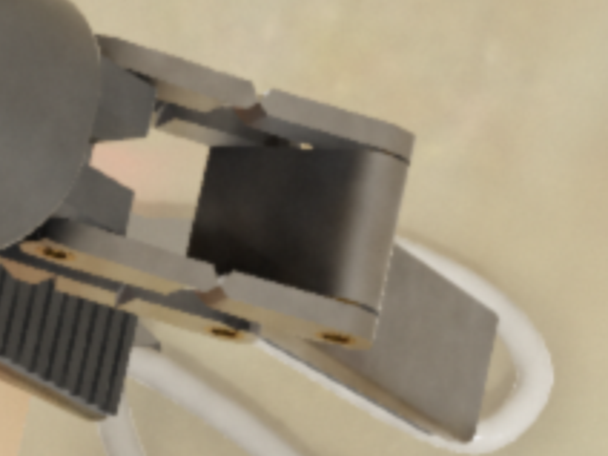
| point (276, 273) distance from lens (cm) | 80.5 |
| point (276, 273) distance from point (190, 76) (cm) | 3.2 |
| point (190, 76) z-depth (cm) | 79.6 |
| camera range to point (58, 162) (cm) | 77.2 |
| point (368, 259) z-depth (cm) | 80.1 |
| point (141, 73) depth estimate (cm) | 79.3 |
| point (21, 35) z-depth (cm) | 76.3 |
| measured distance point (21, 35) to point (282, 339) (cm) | 8.7 |
